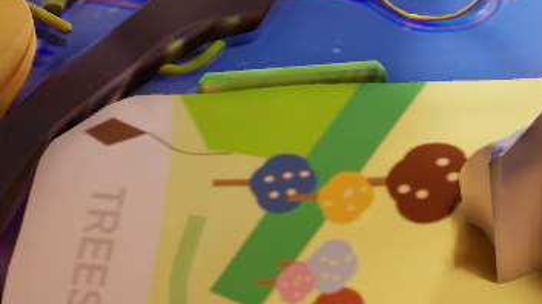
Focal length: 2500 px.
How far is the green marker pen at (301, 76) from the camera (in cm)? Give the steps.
Real size ≈ 8.2 cm
Edge pixels: (198, 83), (385, 71)
Size in pixels = √((385 - 198)² + (83 - 71)²) = 187 px
Distance = focal length × real size / size in pixels = 2500 × 8.2 / 187 = 109.6 cm
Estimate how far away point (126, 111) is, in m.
1.09
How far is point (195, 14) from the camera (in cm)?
112.7
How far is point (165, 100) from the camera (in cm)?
109.3
